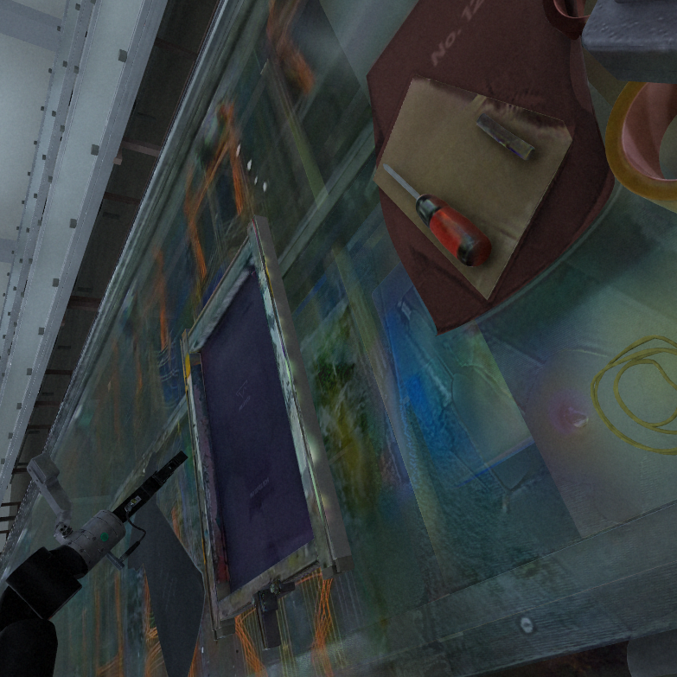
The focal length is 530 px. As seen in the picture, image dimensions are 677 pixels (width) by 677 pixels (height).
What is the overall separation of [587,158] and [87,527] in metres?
0.84

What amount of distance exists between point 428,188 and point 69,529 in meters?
0.72

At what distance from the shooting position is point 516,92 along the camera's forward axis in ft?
1.61

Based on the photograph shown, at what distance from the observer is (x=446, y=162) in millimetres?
560

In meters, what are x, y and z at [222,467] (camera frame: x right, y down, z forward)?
(-0.208, 0.230, 0.981)

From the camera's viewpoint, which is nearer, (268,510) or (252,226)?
(268,510)

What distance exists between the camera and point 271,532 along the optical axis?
814mm

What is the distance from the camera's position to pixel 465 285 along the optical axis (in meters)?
0.53

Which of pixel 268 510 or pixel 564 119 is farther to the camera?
pixel 268 510

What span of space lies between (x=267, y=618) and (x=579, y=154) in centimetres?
67.2

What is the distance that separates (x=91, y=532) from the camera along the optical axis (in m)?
0.83

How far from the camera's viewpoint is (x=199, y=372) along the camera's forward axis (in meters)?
1.11

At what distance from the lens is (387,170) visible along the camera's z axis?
616 millimetres

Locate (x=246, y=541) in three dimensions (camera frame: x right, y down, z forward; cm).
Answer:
(-14.6, 32.2, 87.6)

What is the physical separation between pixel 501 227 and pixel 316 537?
43.3 centimetres

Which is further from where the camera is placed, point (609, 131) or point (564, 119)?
point (564, 119)

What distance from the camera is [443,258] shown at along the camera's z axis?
55.7 cm
